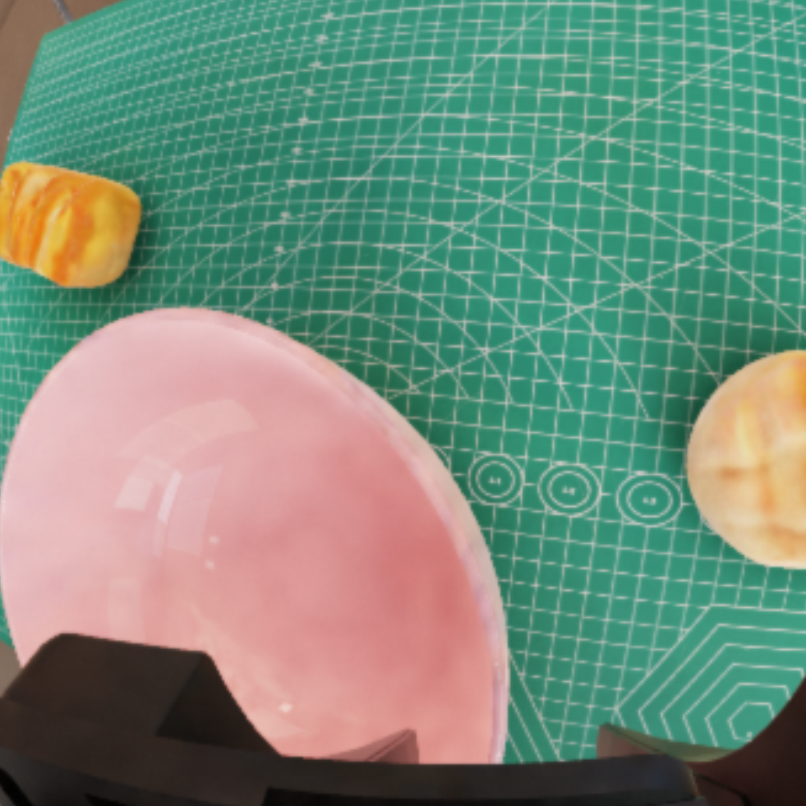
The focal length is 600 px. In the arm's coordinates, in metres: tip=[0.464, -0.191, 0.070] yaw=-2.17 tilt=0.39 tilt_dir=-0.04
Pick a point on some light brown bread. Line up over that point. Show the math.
Light brown bread: pixel (792, 444)
Where the gripper would land: (549, 623)
Error right in the picture ≈ 0.082 m
Error up in the picture ≈ 0.074 m
Picture right, in the arm's axes = (cos(yaw), sin(yaw)) = (cos(-2.17), sin(-2.17)) = (-0.564, -0.826)
Picture up, in the arm's axes = (-sin(yaw), cos(yaw)) = (0.826, -0.564)
Move = error right · picture right + error up · picture up = 0.082 · (-0.564, -0.826) + 0.074 · (0.826, -0.564) = (0.015, -0.109) m
Goal = tip + move = (0.464, -0.191) + (0.015, -0.109) = (0.479, -0.300) m
Distance to move = √(0.015² + (-0.109)²) = 0.110 m
Lined up to begin with (within 0.02 m)? 0.110 ≥ 0.02, so no
